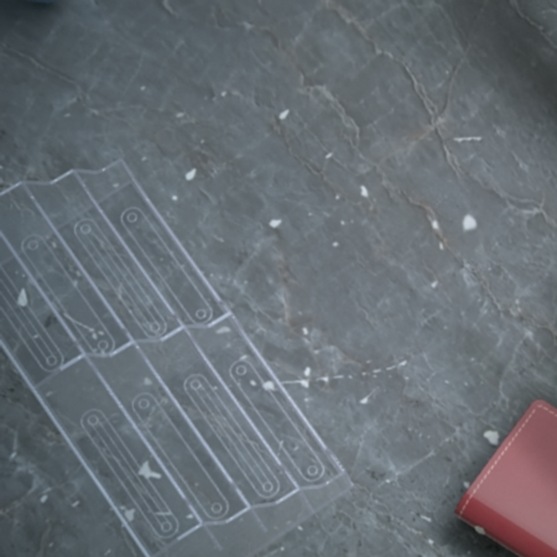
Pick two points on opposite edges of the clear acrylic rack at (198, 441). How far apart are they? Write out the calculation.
Actual size ~ 21.4 cm
Opposite edges: (17, 182), (267, 545)
Size in pixels = sqrt((267 - 17)**2 + (545 - 182)**2) = 441 px
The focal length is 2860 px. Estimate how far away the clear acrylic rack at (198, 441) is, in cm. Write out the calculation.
Depth = focal length * actual size / size in pixels = 2860 * 21.4 / 441 = 138.8 cm
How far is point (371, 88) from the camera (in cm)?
147.1
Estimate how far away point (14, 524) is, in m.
1.396
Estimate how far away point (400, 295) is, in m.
1.434
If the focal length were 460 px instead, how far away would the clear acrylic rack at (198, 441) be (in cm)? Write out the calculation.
Depth = focal length * actual size / size in pixels = 460 * 21.4 / 441 = 22.3 cm
